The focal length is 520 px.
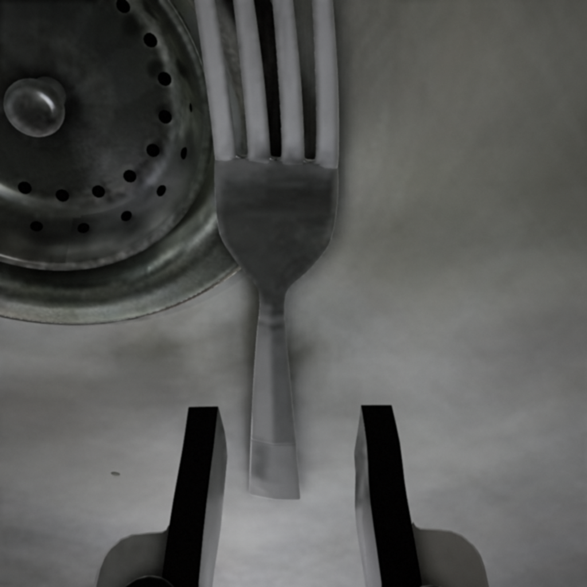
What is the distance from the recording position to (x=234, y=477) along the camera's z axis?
0.211 metres

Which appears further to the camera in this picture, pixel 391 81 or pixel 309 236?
pixel 309 236

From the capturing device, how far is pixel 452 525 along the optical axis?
236mm

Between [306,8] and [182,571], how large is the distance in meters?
0.099

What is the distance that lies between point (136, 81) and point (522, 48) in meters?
0.089

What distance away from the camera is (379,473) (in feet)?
0.340

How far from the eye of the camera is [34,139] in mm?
136

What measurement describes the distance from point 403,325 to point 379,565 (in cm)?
6.9

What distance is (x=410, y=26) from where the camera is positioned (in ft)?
0.290

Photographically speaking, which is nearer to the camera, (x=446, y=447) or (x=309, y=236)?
(x=309, y=236)

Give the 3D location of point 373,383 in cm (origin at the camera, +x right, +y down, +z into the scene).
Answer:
(2.5, 2.9, 16.6)

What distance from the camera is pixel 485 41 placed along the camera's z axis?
89mm

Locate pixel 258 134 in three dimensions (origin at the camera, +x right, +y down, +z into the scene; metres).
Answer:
(-0.007, -0.031, 0.102)

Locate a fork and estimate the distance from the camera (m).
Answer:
[294, 190], 0.113 m

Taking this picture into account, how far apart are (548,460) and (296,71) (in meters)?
0.186

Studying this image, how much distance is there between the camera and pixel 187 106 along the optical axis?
131mm

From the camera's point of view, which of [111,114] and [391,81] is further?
[111,114]

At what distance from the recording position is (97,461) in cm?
19.5
